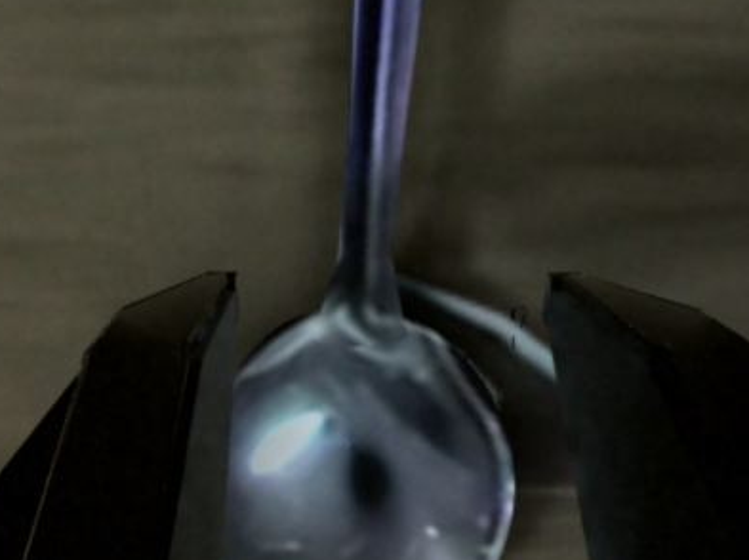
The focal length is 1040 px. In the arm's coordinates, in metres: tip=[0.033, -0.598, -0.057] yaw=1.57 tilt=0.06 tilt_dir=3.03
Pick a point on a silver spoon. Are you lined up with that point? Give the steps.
Silver spoon: pixel (347, 469)
Going straight down, the gripper lands at: (381, 223)
Error right in the image: about -0.002 m
Error up in the image: about -0.046 m
Image right, in the arm's axes = (cos(yaw), sin(yaw)) = (cos(1.57), sin(1.57)) = (0.001, 1.000)
Image up, in the arm's axes = (-sin(yaw), cos(yaw)) = (-1.000, 0.001)
Move = error right * image right + error up * image up = -0.002 * (0.001, 1.000) + (-0.046) * (-1.000, 0.001) = (0.046, -0.002) m
Target = tip + move = (0.033, -0.598) + (0.046, -0.002) = (0.079, -0.600) m
Length of the move = sqrt(0.046^2 + (-0.002)^2) = 0.046 m
Lined up (within 0.02 m)? 0.046 >= 0.02, so no
